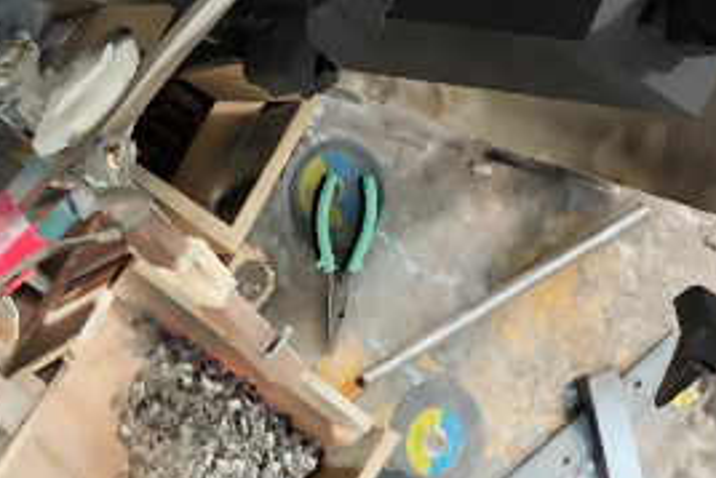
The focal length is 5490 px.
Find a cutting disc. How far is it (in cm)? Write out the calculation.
Pixel: (460, 412)
Opposite edges: (411, 474), (468, 395)
Span in the image = √((468 - 411)² + (474 - 395)²) = 97 px
Physical span ≈ 8.3 cm
Depth = focal length · physical span / span in the image = 5490 · 8.3 / 97 = 469.8 cm
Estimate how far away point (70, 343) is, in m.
4.287
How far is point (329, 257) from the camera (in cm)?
447.8
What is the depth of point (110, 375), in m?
4.388
